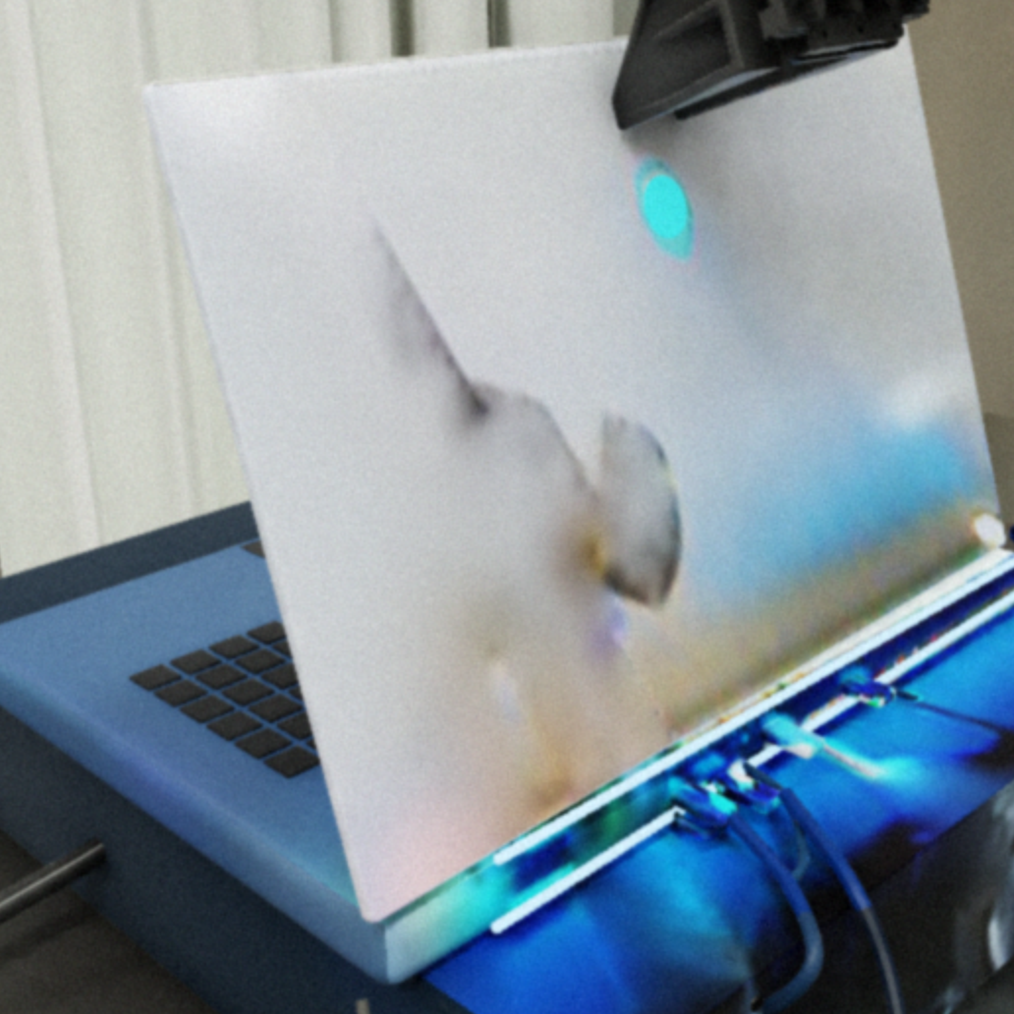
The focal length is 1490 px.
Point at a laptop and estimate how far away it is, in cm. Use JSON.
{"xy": [678, 450], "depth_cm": 55.6}
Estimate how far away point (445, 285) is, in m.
0.482
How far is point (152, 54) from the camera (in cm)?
166.9
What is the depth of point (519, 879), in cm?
49.4
